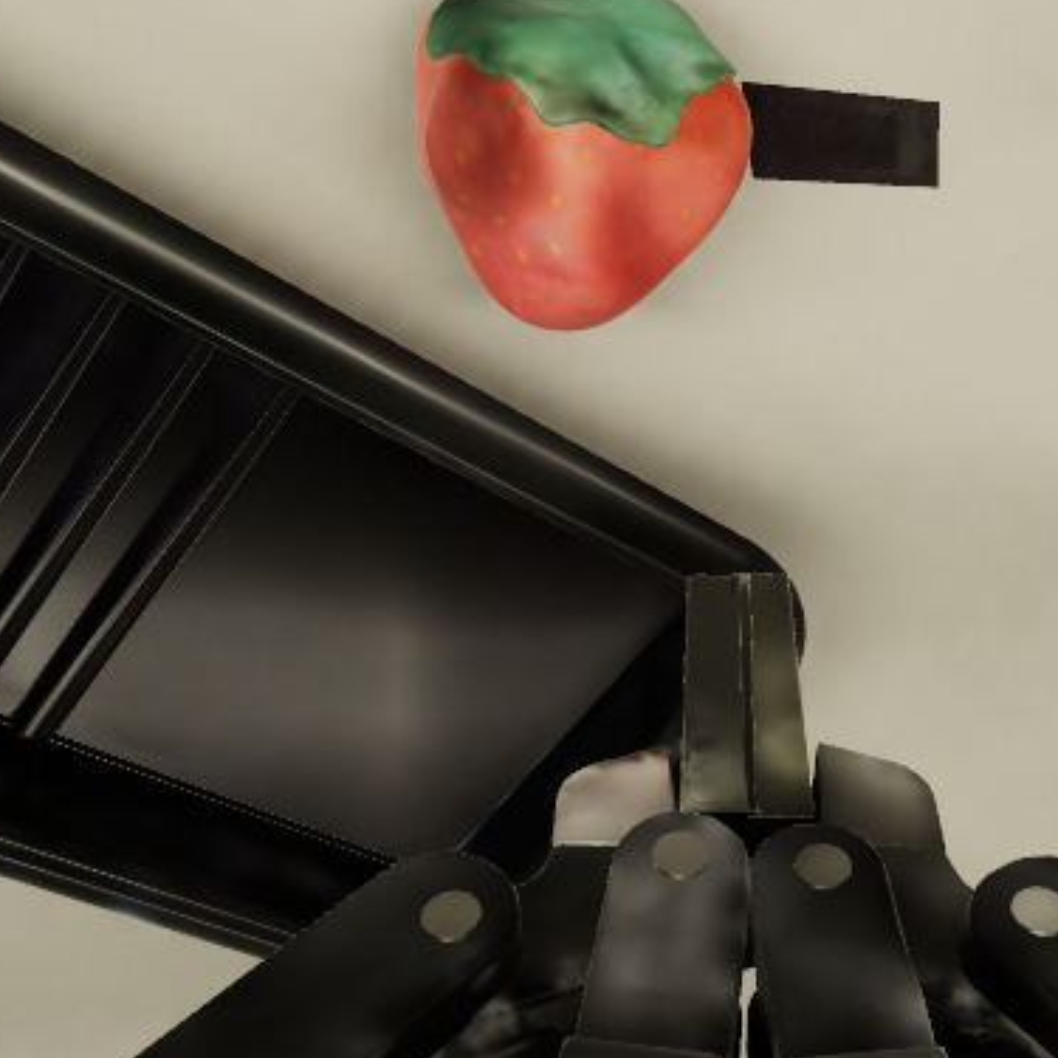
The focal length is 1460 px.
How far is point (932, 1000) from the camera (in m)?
0.120
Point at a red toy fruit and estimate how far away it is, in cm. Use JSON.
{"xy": [619, 128], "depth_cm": 21.5}
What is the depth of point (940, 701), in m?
0.360
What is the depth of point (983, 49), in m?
0.263
